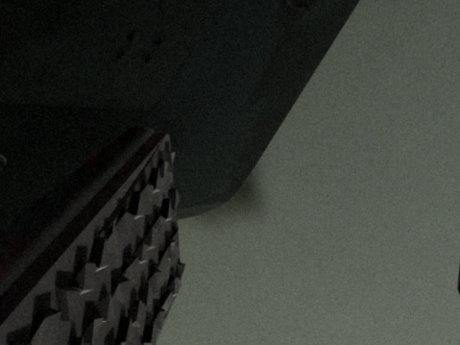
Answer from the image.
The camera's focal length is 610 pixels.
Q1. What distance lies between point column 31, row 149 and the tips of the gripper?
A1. 43.0 centimetres

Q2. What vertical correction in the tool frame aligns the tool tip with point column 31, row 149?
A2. 10.9 centimetres down

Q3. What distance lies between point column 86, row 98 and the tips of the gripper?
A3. 40.4 centimetres

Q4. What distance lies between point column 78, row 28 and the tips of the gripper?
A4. 34.9 centimetres

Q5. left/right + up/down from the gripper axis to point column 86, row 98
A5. 17.8 centimetres to the left and 7.0 centimetres down

